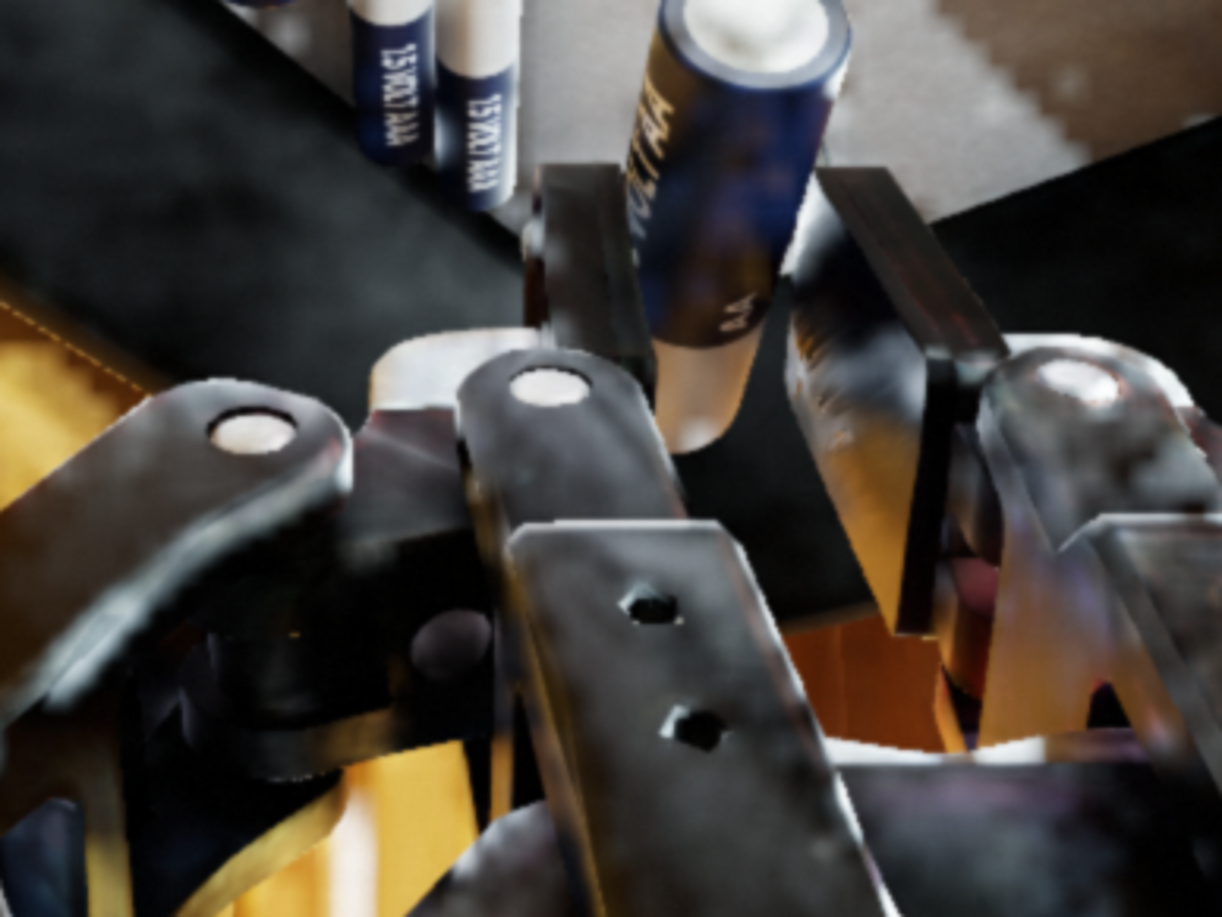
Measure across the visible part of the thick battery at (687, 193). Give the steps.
True size ≈ 1.4 cm
Edge pixels: (624, 174), (796, 226)
Apparent size = sqrt((796 - 624)^2 + (226 - 174)^2) = 180 px
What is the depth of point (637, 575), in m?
0.097
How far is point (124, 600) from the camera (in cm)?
10.4
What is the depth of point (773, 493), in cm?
28.1
